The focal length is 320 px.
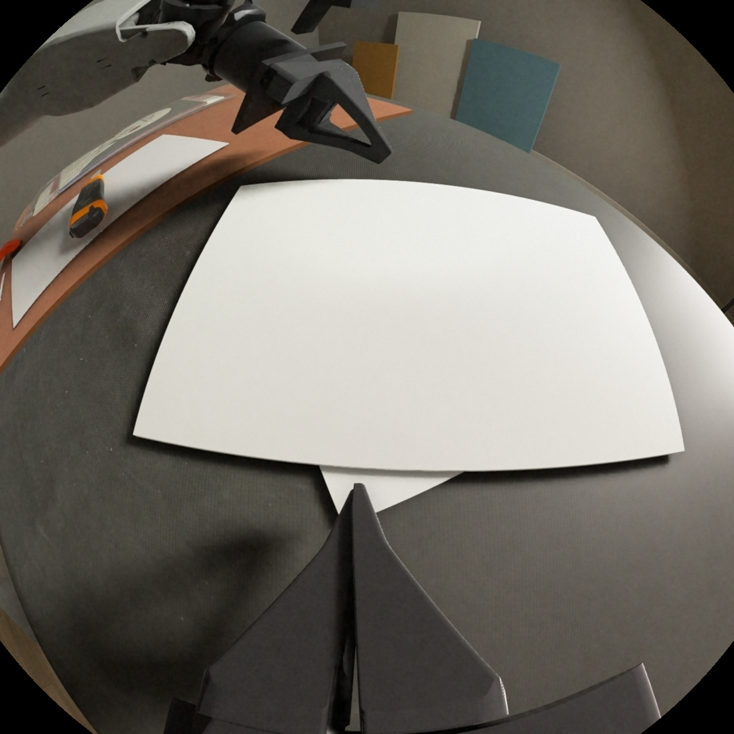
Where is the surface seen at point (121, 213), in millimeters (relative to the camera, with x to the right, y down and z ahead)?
(-233, -146, 211)

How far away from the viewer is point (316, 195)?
0.199 metres

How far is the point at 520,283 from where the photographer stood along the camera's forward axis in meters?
0.161

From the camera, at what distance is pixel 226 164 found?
23.8cm

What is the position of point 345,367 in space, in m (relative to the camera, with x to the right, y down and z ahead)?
(-0.009, 0.000, 0.138)

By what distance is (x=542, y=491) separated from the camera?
0.388ft

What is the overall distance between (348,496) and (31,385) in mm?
254

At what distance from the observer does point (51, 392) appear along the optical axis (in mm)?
139

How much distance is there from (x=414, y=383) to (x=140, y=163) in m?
0.429

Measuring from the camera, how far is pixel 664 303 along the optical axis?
0.171 meters

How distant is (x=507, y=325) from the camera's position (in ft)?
0.485

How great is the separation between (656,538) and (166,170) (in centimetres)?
49.8

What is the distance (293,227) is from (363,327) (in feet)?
0.292

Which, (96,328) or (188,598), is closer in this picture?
(188,598)

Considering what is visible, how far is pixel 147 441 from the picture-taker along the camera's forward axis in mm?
128

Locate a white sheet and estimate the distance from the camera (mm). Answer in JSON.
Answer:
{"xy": [43, 256], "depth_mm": 200}

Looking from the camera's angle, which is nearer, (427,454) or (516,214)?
(427,454)

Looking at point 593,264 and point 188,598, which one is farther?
point 593,264

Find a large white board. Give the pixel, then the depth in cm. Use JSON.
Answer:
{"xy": [266, 330], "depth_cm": 14.7}
